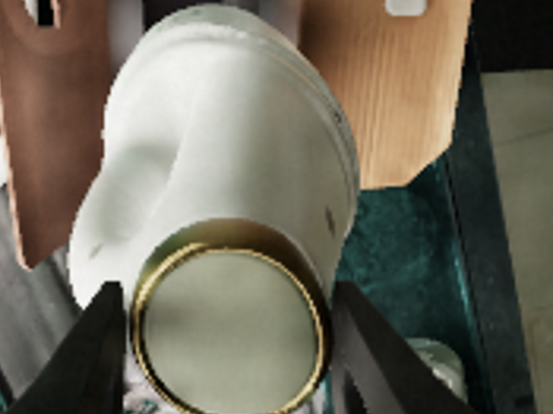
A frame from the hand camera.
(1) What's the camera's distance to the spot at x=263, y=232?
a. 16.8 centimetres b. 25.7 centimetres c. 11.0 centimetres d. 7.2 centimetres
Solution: c
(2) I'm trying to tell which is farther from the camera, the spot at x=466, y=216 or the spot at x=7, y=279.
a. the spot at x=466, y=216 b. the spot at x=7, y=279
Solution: b
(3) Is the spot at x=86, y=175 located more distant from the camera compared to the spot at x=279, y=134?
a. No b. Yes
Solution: b
